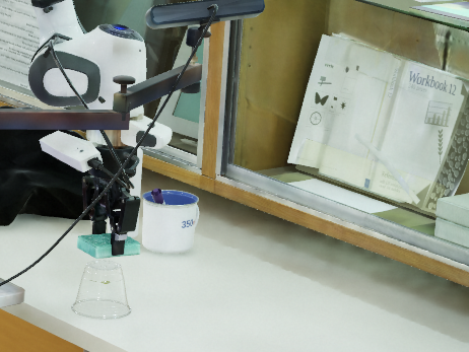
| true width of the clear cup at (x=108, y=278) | 7 cm |
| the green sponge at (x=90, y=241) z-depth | 421 cm |
